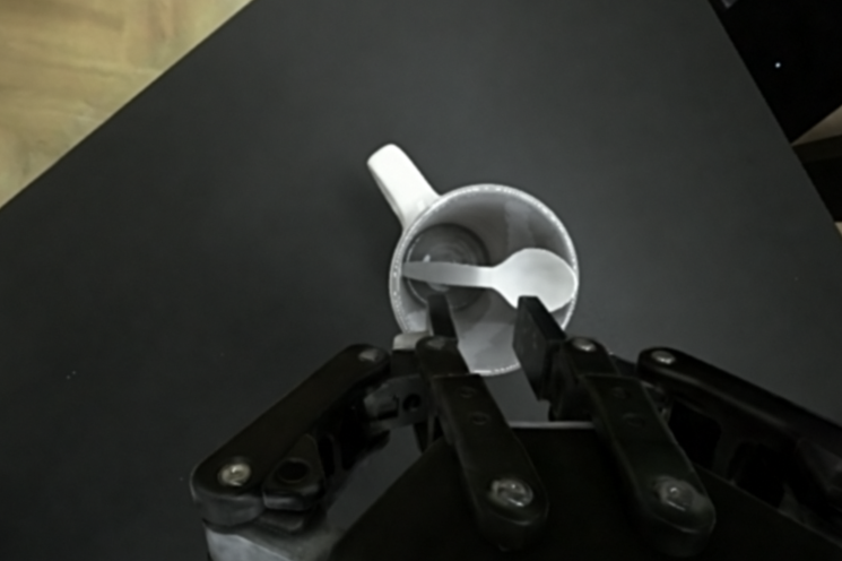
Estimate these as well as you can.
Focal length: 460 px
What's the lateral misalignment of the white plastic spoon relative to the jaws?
right by 4.3 centimeters
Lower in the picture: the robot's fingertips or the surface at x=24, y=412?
the surface at x=24, y=412
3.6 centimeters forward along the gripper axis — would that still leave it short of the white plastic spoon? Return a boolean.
true
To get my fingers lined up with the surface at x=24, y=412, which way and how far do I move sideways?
left by 30.3 centimeters
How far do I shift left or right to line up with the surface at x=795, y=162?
right by 25.1 centimeters
